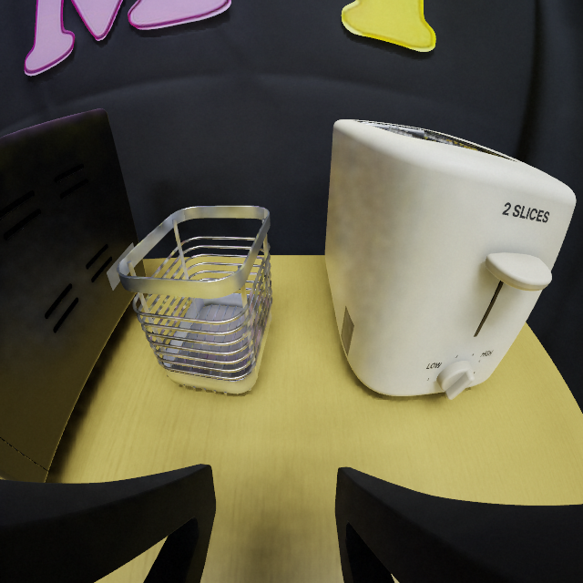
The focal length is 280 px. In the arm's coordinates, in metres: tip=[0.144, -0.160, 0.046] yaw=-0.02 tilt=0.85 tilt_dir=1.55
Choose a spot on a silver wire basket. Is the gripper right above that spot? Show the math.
Silver wire basket: pixel (211, 355)
Going straight down, the gripper lands at: (284, 526)
Gap right in the picture ≈ -0.058 m
Gap up in the picture ≈ 0.123 m
Picture right, in the arm's axes = (cos(yaw), sin(yaw)) = (cos(-0.02), sin(-0.02)) = (1.000, -0.020)
Picture up, in the arm's axes = (-sin(yaw), cos(yaw)) = (0.020, 1.000)
Move = gap right × picture right + gap up × picture up = -0.058 × (1.000, -0.020) + 0.123 × (0.020, 1.000) = (-0.056, 0.124) m
Goal = tip + move = (0.144, -0.160) + (-0.056, 0.124) = (0.088, -0.036) m
Length of the move = √((-0.056)² + 0.124²) = 0.136 m
Lined up (within 0.02 m)? 0.136 ≥ 0.02, so no
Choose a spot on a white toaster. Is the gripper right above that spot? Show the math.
White toaster: pixel (436, 240)
Going straight down, the gripper lands at: (284, 526)
Gap right in the picture ≈ 0.066 m
Gap up in the picture ≈ 0.083 m
Picture right, in the arm's axes = (cos(yaw), sin(yaw)) = (cos(-0.02), sin(-0.02)) = (1.000, -0.020)
Picture up, in the arm's axes = (-sin(yaw), cos(yaw)) = (0.020, 1.000)
Move = gap right × picture right + gap up × picture up = 0.066 × (1.000, -0.020) + 0.083 × (0.020, 1.000) = (0.068, 0.082) m
Goal = tip + move = (0.144, -0.160) + (0.068, 0.082) = (0.212, -0.078) m
Length of the move = √(0.068² + 0.082²) = 0.107 m
Lined up (within 0.02 m)? 0.107 ≥ 0.02, so no
